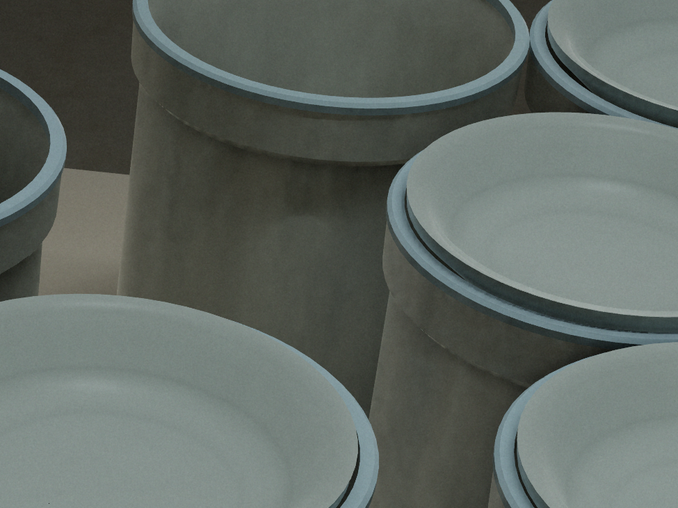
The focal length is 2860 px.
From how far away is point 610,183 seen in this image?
71.7cm

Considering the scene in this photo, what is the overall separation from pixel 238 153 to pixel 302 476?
0.169 metres

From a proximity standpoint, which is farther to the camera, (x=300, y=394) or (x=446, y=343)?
(x=446, y=343)

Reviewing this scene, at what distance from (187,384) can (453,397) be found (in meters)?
0.077

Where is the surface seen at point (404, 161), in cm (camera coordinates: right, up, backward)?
(1.7, 2.4, -73.8)

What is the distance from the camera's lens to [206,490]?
0.592 meters

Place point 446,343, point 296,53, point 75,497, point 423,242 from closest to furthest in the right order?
point 75,497
point 446,343
point 423,242
point 296,53

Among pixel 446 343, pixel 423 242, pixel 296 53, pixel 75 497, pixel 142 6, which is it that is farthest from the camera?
pixel 296 53

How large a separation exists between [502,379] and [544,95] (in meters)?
0.125

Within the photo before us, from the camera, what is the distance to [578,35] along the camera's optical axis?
2.553ft

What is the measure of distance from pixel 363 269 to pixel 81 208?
20.7cm

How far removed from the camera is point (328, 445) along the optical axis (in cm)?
58.7

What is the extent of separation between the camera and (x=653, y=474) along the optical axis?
614mm

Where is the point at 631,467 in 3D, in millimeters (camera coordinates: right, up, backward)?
(63, -46, -614)

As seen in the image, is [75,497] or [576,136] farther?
[576,136]

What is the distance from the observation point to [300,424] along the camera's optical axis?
1.966 feet

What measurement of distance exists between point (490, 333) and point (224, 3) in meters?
0.197

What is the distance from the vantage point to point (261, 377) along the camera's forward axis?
0.611 m

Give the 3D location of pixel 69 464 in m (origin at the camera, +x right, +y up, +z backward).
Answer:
(-0.056, -0.044, -0.594)

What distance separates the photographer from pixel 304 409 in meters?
0.601

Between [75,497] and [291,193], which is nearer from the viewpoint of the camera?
[75,497]

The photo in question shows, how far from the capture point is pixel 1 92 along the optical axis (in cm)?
71.8

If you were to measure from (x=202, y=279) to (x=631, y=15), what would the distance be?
14.4 centimetres
